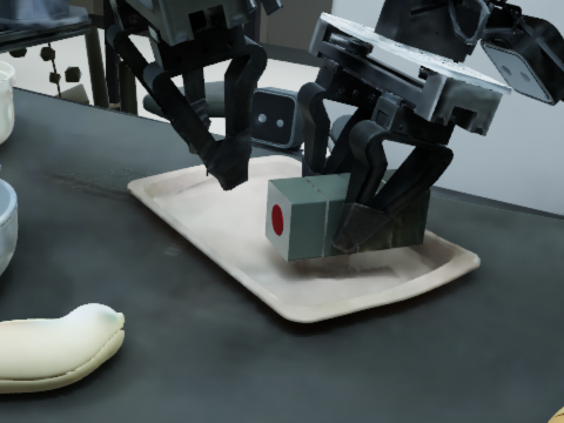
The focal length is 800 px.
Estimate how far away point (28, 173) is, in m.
0.602
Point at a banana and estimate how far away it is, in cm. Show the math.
Pixel: (73, 347)
Opposite edges: (19, 319), (34, 391)
Span in pixels = sqrt((34 - 19)**2 + (391 - 319)**2) = 74 px
Physical span ~ 3.3 cm
Distance from the camera = focal length * physical span / span in pixels = 800 * 3.3 / 74 = 35.7 cm
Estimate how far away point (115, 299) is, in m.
0.441
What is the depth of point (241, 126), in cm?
37.5
